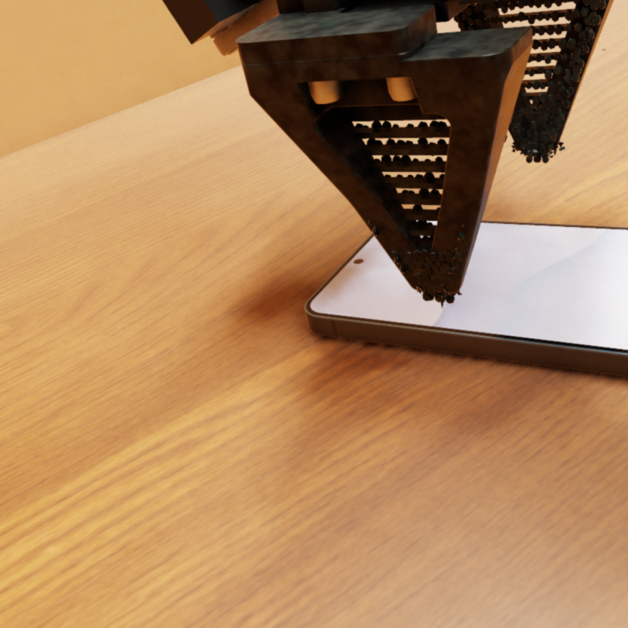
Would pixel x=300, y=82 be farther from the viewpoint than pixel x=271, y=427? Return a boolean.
false
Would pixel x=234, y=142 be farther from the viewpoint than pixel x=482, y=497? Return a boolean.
true
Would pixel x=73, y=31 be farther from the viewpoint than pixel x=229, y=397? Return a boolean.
true
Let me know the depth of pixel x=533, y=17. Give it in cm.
28.0 cm
